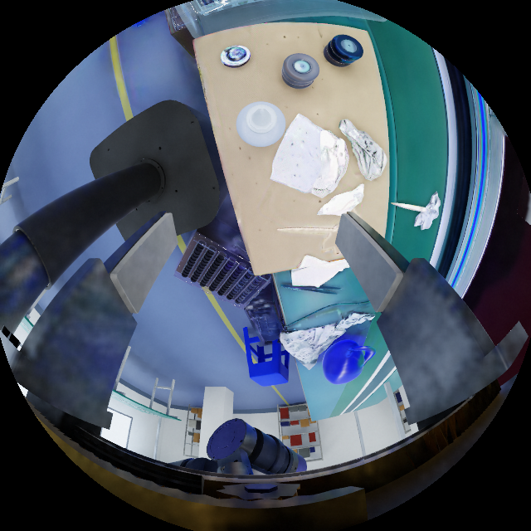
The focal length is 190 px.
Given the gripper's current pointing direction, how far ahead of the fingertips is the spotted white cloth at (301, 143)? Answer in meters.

The fingertips would come level with the spotted white cloth at (301, 143) after a forward move of 0.195 metres.

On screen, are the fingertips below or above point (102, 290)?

The fingertips appear above point (102, 290) in the picture.

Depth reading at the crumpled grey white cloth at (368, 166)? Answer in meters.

Measured from the camera, the crumpled grey white cloth at (368, 166) is 0.233 metres away.

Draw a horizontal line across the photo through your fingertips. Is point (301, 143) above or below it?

In the photo, point (301, 143) is above the fingertips.

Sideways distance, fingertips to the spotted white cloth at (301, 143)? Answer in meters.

The horizontal offset in the image from the tool tip to the spotted white cloth at (301, 143) is 0.062 metres to the right.

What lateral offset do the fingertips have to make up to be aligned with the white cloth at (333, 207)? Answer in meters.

Measured left/right from the fingertips, the white cloth at (333, 207) sits 0.119 metres to the right.

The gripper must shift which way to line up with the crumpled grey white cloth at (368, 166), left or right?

To center on the crumpled grey white cloth at (368, 166), the arm must translate right.

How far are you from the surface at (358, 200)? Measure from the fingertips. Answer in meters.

The surface at (358, 200) lies roughly 0.254 metres from the fingertips.

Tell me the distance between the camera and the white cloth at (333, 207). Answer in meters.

From where the picture was taken, the white cloth at (333, 207) is about 0.277 metres away.

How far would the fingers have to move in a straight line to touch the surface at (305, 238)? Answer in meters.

The surface at (305, 238) is located 0.239 metres from the end effector's fingertips.

